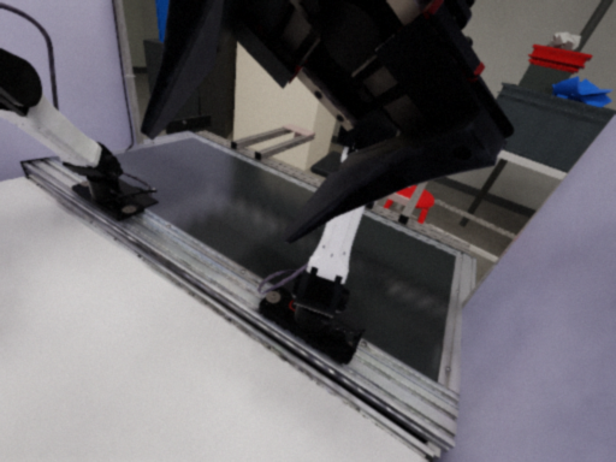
1. Which is the closer of the two, the spot at (549, 130) or the spot at (124, 70)?
The spot at (124, 70)
2. So how far is the spot at (124, 70) from the spot at (128, 416)? Round it.
Approximately 97 cm
3. Camera-to-spot at (602, 98) range? Round it.
Approximately 133 cm
4. Judging from the image, how far is the spot at (87, 366) from the spot at (296, 426)? Round it.
Approximately 33 cm
